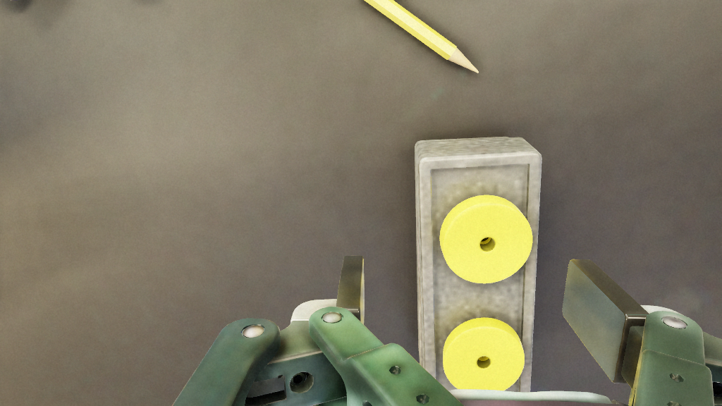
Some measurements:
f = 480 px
The yellow disc at pixel 503,345 is at a depth of 20.6 cm.
In camera coordinates, the yellow pencil at pixel 450,55 has a depth of 22.6 cm.
The camera is separated from the spot at pixel 543,68 by 23.3 cm.
The depth of the spot at pixel 652,233 is 25.7 cm.
The spot at pixel 702,6 sits 22.2 cm from the camera.
In this photo, of the spot at pixel 34,378 and the spot at pixel 453,346, the one closer to the camera is the spot at pixel 453,346.
The distance of the yellow pencil at pixel 450,55 from the yellow disc at pixel 503,345 is about 13.5 cm.
Seen from the camera, the spot at pixel 1,396 lies at a depth of 30.8 cm.
